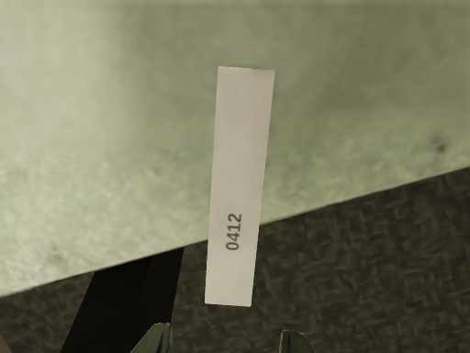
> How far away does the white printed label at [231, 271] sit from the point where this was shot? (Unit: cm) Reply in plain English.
The distance from the camera to the white printed label at [231, 271] is 13.5 cm.
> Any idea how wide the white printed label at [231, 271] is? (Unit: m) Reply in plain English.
From the image, the width of the white printed label at [231, 271] is estimated at 0.012 m.
